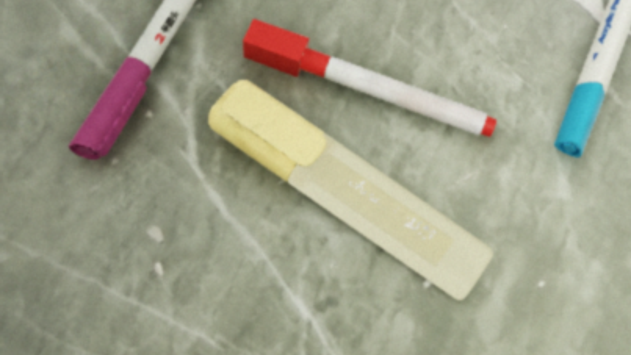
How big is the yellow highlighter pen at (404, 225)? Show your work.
Real size ≈ 7.4 cm
Edge pixels: (313, 162), (478, 277)
Size in the image = √((478 - 313)² + (277 - 162)²) = 201 px
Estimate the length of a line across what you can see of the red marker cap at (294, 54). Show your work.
Real size ≈ 3.4 cm
Edge pixels: (244, 37), (326, 65)
Size in the image = √((326 - 244)² + (65 - 37)²) = 87 px
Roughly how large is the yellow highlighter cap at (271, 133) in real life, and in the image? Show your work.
Real size ≈ 4.4 cm
Edge pixels: (220, 98), (313, 162)
Size in the image = √((313 - 220)² + (162 - 98)²) = 113 px
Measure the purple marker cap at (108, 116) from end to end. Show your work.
Real size ≈ 4.2 cm
Edge pixels: (83, 157), (143, 62)
Size in the image = √((143 - 83)² + (157 - 62)²) = 112 px
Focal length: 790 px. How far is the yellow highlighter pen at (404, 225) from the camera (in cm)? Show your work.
Distance from the camera = focal length × real size / size in the image = 790 × 7.4 / 201 = 29.1 cm
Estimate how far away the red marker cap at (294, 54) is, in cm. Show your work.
Distance from the camera = focal length × real size / size in the image = 790 × 3.4 / 87 = 30.9 cm
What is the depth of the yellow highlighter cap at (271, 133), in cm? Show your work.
Distance from the camera = focal length × real size / size in the image = 790 × 4.4 / 113 = 30.8 cm
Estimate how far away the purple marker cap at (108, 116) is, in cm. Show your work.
Distance from the camera = focal length × real size / size in the image = 790 × 4.2 / 112 = 29.6 cm
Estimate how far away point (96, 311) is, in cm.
28.1
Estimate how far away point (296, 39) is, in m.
0.312
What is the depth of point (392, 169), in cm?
31.5
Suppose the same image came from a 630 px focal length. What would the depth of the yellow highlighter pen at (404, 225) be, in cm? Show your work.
Distance from the camera = focal length × real size / size in the image = 630 × 7.4 / 201 = 23.2 cm
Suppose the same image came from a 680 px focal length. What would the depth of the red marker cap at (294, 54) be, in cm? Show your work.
Distance from the camera = focal length × real size / size in the image = 680 × 3.4 / 87 = 26.6 cm
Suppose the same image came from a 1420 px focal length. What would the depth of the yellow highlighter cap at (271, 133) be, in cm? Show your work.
Distance from the camera = focal length × real size / size in the image = 1420 × 4.4 / 113 = 55.3 cm
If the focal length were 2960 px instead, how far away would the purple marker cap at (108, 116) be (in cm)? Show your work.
Distance from the camera = focal length × real size / size in the image = 2960 × 4.2 / 112 = 111.0 cm
